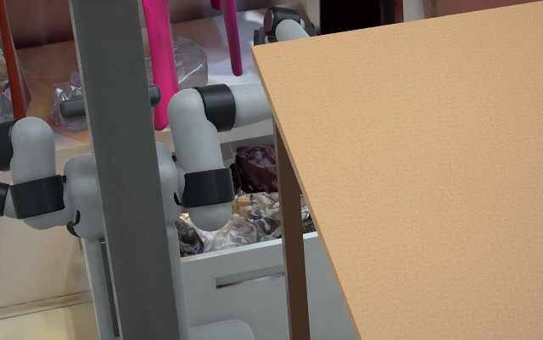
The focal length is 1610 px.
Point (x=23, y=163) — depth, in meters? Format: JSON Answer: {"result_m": 2.83}
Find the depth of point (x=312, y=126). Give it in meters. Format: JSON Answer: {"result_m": 2.44}
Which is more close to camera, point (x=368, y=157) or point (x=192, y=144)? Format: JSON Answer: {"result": "point (x=368, y=157)"}
